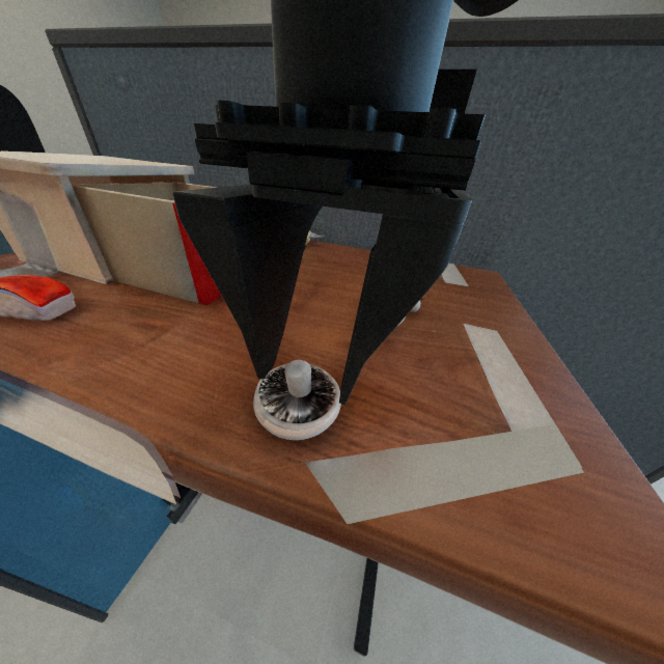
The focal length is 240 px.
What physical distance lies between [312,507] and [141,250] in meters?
0.251

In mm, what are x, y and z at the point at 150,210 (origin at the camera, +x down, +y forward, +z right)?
(-98, 196, -145)

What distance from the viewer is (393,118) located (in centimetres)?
6.5

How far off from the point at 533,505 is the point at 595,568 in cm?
2.3

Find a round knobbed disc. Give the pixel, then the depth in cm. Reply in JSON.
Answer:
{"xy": [282, 406], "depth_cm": 12.5}

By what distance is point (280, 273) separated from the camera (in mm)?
115

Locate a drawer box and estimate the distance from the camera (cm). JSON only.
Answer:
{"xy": [60, 220], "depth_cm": 22.3}

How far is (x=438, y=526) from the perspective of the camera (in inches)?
4.05

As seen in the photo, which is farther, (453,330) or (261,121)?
(453,330)

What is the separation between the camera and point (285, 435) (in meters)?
0.117

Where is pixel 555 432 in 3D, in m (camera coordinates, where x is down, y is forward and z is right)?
(0.060, 0.146, 0.133)

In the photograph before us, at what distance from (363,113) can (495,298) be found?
30.7cm

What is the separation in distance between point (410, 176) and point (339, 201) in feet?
0.064

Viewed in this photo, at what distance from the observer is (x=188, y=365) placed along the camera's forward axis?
0.167 m

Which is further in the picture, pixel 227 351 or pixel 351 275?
pixel 351 275

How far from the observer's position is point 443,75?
0.428ft

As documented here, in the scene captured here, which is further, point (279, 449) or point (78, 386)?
point (78, 386)

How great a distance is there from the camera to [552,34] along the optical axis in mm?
254

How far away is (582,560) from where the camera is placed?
9.7cm
